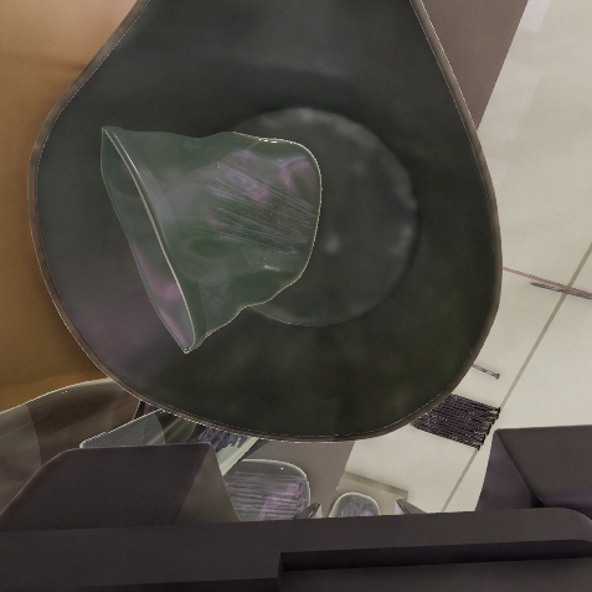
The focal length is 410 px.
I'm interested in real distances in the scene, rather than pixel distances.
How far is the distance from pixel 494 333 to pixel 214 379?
0.845ft

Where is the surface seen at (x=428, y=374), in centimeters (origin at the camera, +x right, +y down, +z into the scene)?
(8.4, 4.7, 25.4)

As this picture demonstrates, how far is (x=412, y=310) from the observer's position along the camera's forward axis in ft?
0.929

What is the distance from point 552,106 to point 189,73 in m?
0.262

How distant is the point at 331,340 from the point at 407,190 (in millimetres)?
128

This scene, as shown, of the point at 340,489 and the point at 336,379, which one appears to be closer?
the point at 336,379

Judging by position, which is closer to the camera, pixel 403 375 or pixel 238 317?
pixel 403 375

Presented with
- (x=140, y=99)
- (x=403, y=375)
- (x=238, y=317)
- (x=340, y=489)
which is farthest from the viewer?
(x=340, y=489)

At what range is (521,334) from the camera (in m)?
0.374

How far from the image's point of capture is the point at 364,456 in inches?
19.39

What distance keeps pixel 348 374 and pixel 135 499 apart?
0.859ft

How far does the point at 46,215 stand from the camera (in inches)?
9.65

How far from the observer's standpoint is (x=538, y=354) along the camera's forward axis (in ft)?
1.248

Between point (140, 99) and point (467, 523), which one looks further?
point (140, 99)

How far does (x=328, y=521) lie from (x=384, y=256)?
264 mm

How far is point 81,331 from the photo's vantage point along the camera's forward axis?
0.278 m

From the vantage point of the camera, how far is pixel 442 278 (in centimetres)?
25.7

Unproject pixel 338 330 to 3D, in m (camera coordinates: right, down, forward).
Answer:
(0.036, 0.025, 0.325)

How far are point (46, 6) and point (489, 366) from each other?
1.405ft

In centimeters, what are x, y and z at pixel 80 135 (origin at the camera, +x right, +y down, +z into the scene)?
(-11.3, -8.7, 22.6)

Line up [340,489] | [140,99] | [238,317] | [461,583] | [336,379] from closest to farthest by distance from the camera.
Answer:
[461,583]
[140,99]
[336,379]
[238,317]
[340,489]

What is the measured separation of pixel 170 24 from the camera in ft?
0.614

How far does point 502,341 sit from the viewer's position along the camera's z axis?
38.3cm
